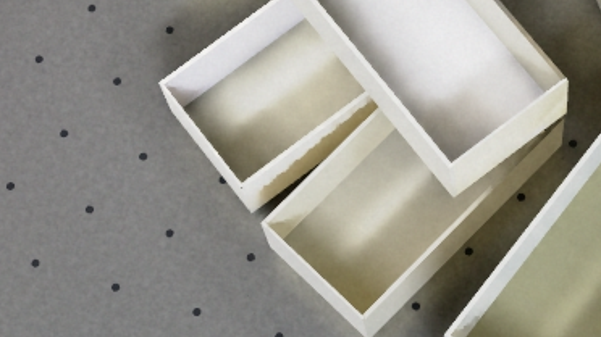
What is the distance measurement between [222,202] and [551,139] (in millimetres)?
189

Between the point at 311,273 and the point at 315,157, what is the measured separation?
80 mm

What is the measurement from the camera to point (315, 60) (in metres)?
1.23

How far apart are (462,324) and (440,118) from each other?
0.414 ft

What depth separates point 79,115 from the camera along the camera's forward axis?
123.2 centimetres

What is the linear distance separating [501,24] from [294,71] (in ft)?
0.47

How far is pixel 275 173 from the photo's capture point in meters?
1.17

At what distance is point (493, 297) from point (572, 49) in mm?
177

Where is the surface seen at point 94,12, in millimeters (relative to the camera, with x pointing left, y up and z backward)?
(119, 91, -1249)

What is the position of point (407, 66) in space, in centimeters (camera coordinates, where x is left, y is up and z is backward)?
(-5.8, 5.5, -116.5)

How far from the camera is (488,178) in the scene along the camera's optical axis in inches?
47.15

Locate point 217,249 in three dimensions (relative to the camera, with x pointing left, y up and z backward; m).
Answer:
(0.046, -0.045, -1.203)

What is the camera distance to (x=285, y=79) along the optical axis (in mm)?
1226

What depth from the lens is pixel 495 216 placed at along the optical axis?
3.919 ft

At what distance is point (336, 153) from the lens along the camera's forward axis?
45.53 inches

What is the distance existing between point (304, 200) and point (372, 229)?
46 mm

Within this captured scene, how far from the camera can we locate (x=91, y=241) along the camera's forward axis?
3.970ft

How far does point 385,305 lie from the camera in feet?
3.76
